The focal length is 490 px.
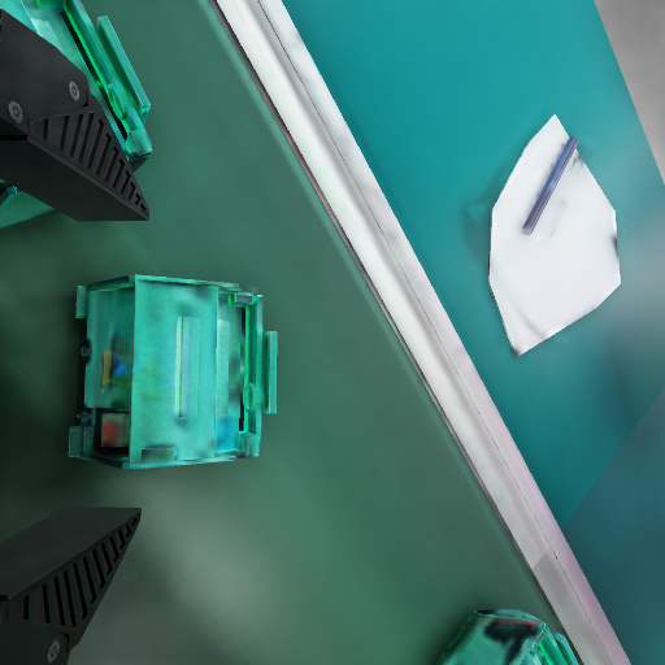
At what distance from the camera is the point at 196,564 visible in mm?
231

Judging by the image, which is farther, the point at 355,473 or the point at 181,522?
the point at 355,473

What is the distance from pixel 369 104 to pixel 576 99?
20.7 cm

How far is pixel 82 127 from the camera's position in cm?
13.6

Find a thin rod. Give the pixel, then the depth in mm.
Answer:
[526, 229], 339 mm

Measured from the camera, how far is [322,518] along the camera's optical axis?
265 mm

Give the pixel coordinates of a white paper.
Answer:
[568,240]

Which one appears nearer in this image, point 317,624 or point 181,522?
point 181,522

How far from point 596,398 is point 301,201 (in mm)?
277

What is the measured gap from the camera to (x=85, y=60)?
0.20 m

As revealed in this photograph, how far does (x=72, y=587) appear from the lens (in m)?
0.13

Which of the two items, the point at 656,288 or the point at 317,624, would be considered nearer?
the point at 317,624

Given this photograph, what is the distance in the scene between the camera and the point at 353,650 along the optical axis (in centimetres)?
26.9

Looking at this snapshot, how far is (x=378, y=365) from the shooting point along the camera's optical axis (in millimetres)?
289

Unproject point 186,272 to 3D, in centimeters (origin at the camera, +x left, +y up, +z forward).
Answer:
(7.2, 3.0, 23.8)

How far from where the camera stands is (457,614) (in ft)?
1.00

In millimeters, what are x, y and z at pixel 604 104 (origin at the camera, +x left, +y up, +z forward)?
(-229, 192, 409)

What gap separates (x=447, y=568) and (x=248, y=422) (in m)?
0.18

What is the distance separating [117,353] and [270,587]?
0.14m
